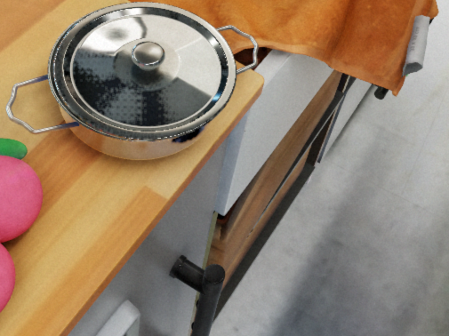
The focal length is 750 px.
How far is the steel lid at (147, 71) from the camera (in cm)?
40.2
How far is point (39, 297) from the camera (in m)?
0.350
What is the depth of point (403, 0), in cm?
58.0
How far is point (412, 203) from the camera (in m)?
1.118
